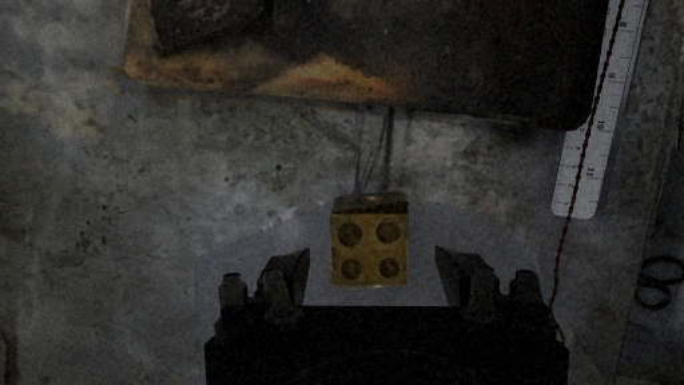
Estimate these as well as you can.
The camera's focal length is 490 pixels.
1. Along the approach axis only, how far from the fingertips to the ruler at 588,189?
About 32 mm along the axis.
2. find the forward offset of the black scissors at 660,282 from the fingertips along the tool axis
275 mm ahead.
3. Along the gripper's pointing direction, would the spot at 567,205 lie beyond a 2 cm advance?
yes
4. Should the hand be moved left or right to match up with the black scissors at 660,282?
The black scissors at 660,282? right.
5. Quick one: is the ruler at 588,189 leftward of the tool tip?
no
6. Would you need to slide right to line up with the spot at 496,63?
yes
